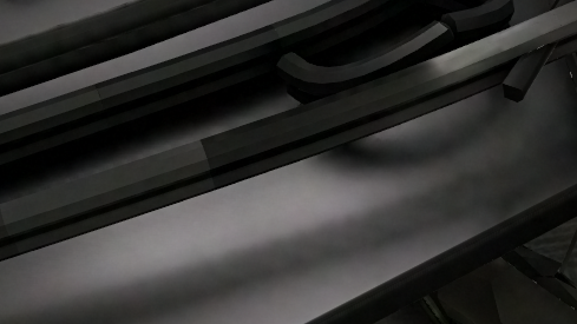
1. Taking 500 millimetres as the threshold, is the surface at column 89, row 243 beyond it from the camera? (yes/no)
No
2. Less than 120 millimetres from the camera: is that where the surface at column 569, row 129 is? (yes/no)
No
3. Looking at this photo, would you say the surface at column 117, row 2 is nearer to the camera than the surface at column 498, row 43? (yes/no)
No
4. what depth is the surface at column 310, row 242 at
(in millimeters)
267 millimetres
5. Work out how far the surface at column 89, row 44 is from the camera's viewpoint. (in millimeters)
279 millimetres
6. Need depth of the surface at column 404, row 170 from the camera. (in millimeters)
280 millimetres
